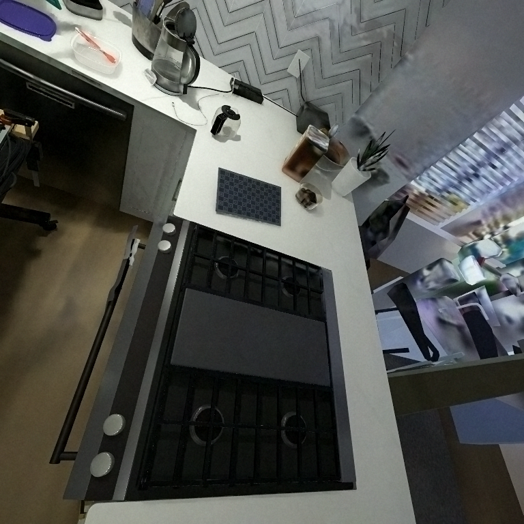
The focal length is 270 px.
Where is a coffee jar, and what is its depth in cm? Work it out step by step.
Pixel: (228, 124)
Edge pixels: (221, 135), (232, 107)
Size in pixels = √((232 − 221)² + (135 − 107)²) = 30 px
Physical size ≈ 14.0 cm
Distance from the camera = focal length × physical size / size in pixels = 270 × 14.0 / 30 = 126.0 cm
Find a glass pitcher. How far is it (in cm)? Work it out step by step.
Pixel: (175, 74)
Edge pixels: (157, 43), (198, 54)
Size in pixels = √((198 − 157)² + (54 − 43)²) = 42 px
Physical size ≈ 17.4 cm
Distance from the camera = focal length × physical size / size in pixels = 270 × 17.4 / 42 = 111.9 cm
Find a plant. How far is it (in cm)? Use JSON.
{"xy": [360, 173], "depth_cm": 146.5}
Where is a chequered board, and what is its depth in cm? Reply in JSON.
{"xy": [249, 200], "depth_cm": 112.8}
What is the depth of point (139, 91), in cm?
115.6
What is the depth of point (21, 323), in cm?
133.2
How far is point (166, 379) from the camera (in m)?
0.68
